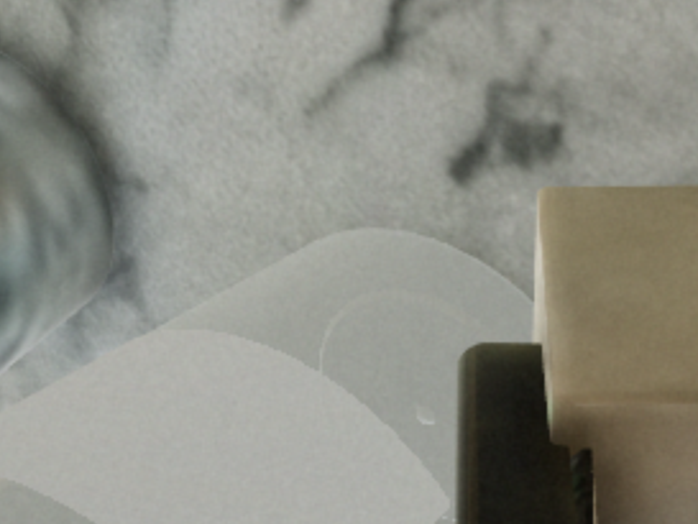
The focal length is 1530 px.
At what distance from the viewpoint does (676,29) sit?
0.803 ft

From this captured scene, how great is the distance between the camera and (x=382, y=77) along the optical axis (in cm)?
28.4

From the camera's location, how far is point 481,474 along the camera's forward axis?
8.7cm

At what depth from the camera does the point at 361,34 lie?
283 mm

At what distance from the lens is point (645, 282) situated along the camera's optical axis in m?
0.10

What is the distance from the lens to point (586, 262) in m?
0.10

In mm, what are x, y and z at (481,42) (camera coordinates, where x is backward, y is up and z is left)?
(-268, 38, -23)

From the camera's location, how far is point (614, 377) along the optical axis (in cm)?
8.9

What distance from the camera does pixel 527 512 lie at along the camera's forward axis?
8.3cm

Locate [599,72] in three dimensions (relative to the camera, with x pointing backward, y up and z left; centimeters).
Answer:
(-25.7, 3.2, -4.2)

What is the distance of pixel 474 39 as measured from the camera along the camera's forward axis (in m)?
0.27
